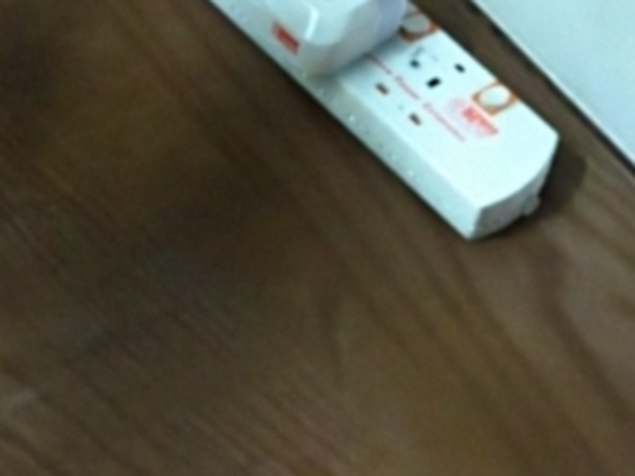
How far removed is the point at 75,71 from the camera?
1359 mm

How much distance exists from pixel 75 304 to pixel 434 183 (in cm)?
17.4

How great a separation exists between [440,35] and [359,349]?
174 mm

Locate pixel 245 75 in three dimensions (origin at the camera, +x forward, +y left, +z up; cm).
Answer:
(137.4, 3.3, 7.5)

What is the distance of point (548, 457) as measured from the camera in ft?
4.148

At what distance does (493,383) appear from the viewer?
1.284 m

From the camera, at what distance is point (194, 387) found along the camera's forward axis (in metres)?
1.258

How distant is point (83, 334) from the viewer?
4.154 ft

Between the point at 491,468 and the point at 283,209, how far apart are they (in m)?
0.159

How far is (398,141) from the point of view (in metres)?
1.335

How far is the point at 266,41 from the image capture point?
137.7 centimetres

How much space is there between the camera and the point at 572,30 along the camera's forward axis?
1.374 m

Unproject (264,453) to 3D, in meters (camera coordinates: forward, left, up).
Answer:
(1.242, 0.022, -0.090)

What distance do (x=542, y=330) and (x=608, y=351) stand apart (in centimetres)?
3.0
